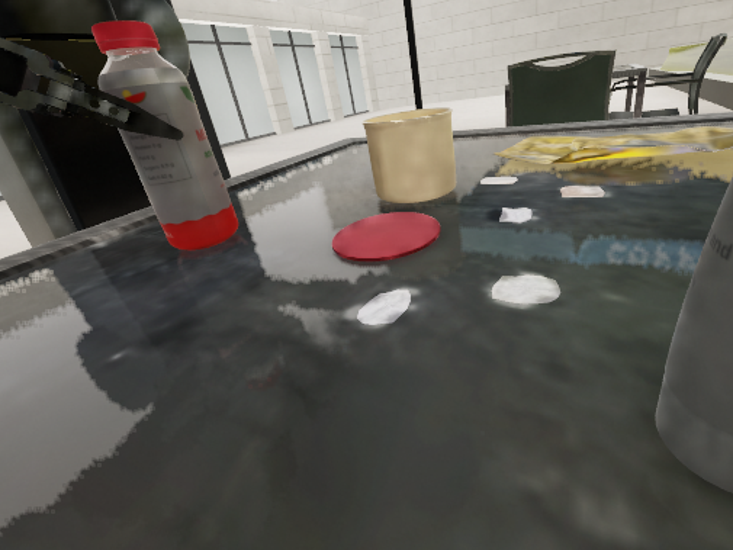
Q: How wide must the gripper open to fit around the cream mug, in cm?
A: Around 9 centimetres across.
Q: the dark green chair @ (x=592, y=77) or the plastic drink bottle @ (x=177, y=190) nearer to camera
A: That's the plastic drink bottle.
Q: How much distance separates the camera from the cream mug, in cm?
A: It's roughly 32 centimetres from the lens.
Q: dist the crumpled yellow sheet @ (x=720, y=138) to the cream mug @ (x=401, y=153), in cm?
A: That's roughly 33 centimetres.
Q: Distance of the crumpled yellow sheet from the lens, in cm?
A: I'd say 36 centimetres.
